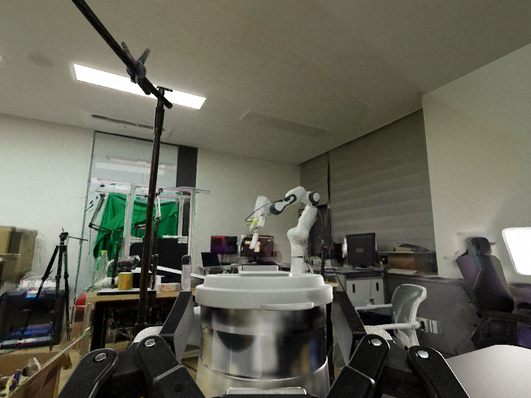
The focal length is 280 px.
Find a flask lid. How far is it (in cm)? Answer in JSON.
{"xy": [243, 293], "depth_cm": 14.3}
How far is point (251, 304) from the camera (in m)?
0.141
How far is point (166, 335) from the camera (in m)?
0.129
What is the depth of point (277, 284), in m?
0.148
